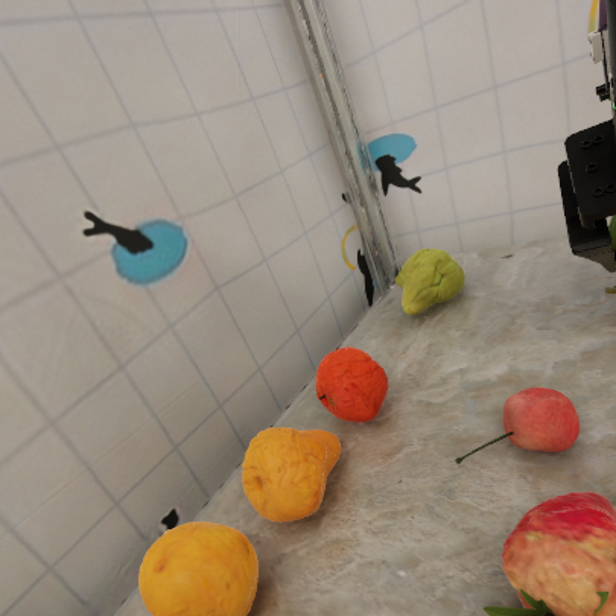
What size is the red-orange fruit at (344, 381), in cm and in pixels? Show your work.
True size ≈ 6.2 cm
Opposite edges: (318, 368), (383, 400)
Size in pixels = sqrt((383 - 318)^2 + (400 - 368)^2) = 72 px
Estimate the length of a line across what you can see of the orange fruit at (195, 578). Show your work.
True size ≈ 6.7 cm
Opposite edges: (141, 565), (255, 593)
Size in pixels = sqrt((255 - 141)^2 + (593 - 565)^2) = 117 px
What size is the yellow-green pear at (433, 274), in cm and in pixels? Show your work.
True size ≈ 7.2 cm
Opposite edges: (403, 289), (457, 263)
Size in pixels = sqrt((457 - 403)^2 + (289 - 263)^2) = 60 px
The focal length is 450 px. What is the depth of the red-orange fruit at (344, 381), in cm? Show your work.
Depth = focal length * true size / size in pixels = 450 * 6.2 / 72 = 38.8 cm
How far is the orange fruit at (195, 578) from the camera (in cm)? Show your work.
Depth = focal length * true size / size in pixels = 450 * 6.7 / 117 = 25.8 cm
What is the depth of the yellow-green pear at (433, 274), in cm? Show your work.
Depth = focal length * true size / size in pixels = 450 * 7.2 / 60 = 54.0 cm
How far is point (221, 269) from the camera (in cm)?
47.6
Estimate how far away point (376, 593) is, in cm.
25.3
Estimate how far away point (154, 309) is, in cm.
41.2
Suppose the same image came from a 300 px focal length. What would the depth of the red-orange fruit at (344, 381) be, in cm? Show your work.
Depth = focal length * true size / size in pixels = 300 * 6.2 / 72 = 25.8 cm
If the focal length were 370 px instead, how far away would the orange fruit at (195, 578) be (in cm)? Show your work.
Depth = focal length * true size / size in pixels = 370 * 6.7 / 117 = 21.2 cm
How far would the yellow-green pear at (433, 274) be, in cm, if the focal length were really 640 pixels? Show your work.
Depth = focal length * true size / size in pixels = 640 * 7.2 / 60 = 76.8 cm
